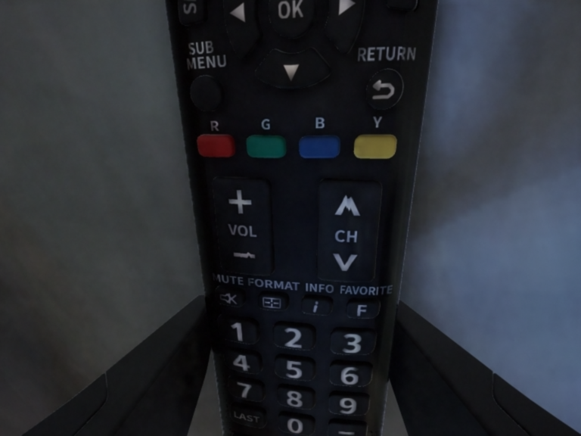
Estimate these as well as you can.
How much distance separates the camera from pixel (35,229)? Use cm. 14.4 cm.
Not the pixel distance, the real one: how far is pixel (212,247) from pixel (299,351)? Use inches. 1.4 in.
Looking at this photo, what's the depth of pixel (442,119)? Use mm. 88 mm.
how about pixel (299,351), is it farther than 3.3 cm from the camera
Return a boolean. True
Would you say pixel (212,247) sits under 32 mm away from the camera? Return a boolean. False
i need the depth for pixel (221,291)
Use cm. 7.7 cm.
